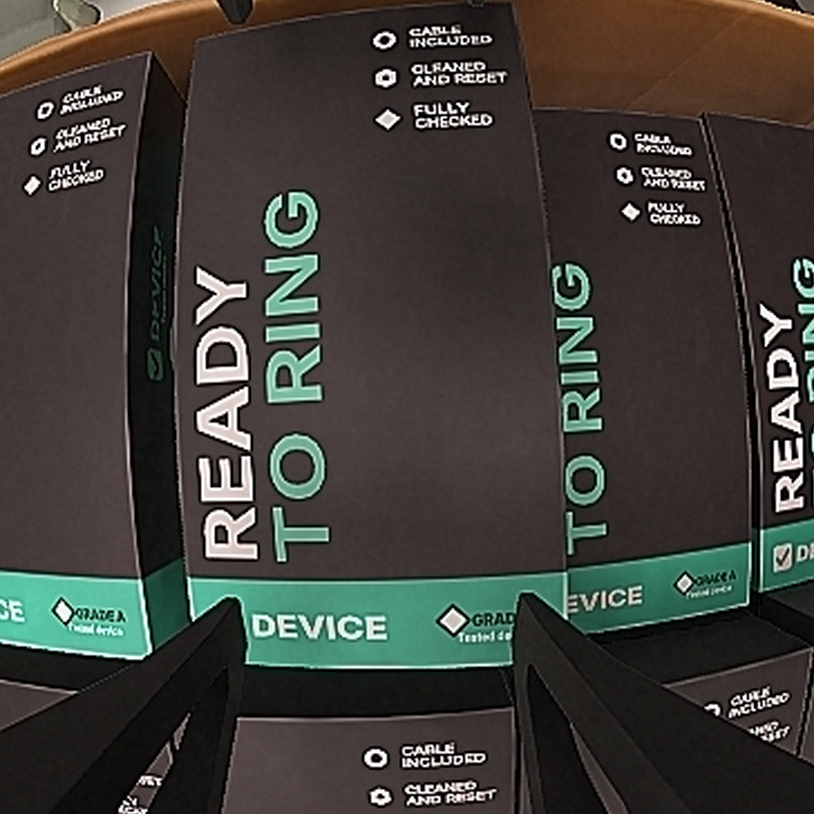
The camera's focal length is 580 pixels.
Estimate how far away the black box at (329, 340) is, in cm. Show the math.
Physical size ≈ 10.4 cm
Edges: (174, 348), (556, 330)
Size in pixels = √((556 − 174)² + (348 − 330)²) = 382 px
Distance from the camera = focal length × physical size ÷ size in pixels = 580 × 10.4 ÷ 382 = 15.8 cm
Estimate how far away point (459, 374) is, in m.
0.145
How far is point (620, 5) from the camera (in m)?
0.171
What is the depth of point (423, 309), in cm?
14.6
